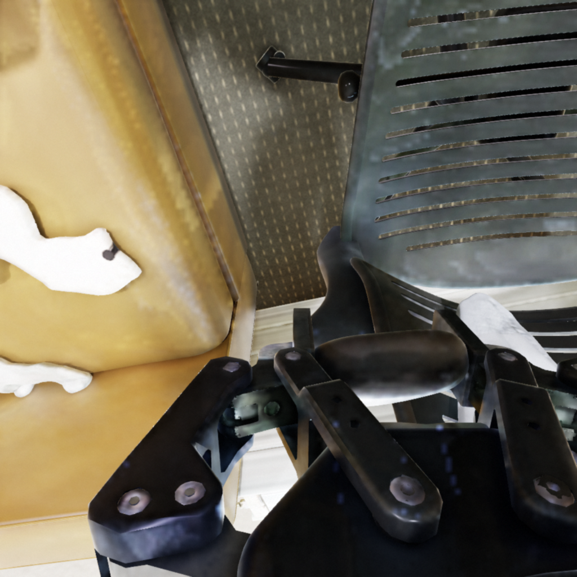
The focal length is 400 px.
Let me know the depth of the black chair at (358, 346). Give it in m.
Answer: 0.125 m.
What distance is the point at (566, 102) from the camera at, in m?
Answer: 0.450 m.
Order the point at (119, 506) and the point at (396, 349) by distance to the camera: which is closest?
Answer: The point at (119, 506).
How far away from the viewer does the point at (380, 62) sit, in m?
Answer: 0.385 m.
So how much further back is the point at (67, 380) than the point at (237, 407), then, in m?
Answer: 0.540 m.
